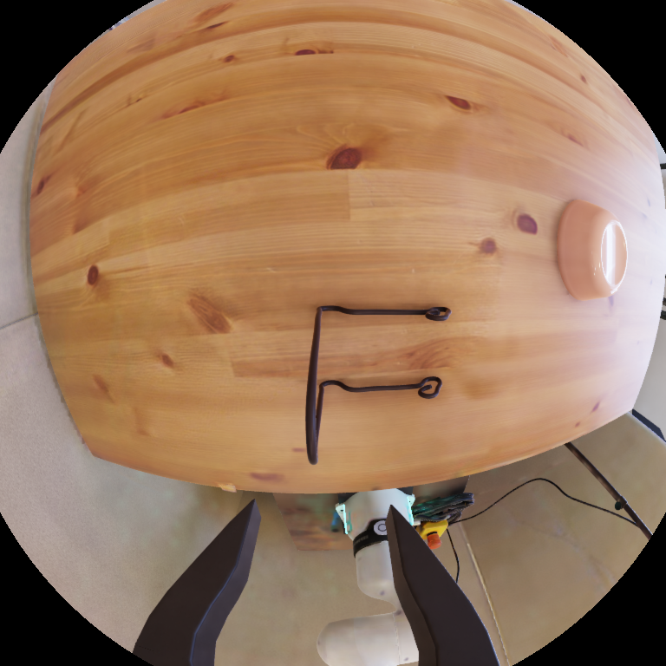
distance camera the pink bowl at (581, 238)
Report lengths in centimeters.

The distance from the camera to the pink bowl at (581, 238) is 17 centimeters.

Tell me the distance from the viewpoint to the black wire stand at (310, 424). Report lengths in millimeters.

Measured from the camera, the black wire stand at (310, 424) is 110 millimeters away.

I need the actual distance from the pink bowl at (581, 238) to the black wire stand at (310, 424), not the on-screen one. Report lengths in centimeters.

Going straight from the pink bowl at (581, 238) to the black wire stand at (310, 424) covers 31 centimeters.

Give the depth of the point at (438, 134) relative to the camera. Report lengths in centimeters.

The camera sees the point at (438, 134) at a depth of 18 centimeters.

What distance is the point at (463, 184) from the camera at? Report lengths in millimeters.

The distance between the lens and the point at (463, 184) is 192 millimeters.

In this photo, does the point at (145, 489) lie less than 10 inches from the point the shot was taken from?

No

